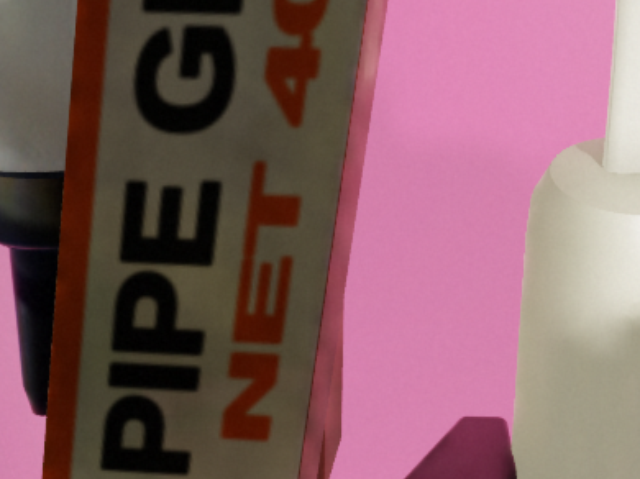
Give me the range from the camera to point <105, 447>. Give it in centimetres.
13.3 centimetres
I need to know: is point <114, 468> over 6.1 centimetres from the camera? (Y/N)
Y
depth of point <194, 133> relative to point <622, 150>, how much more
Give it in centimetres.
4.0 centimetres
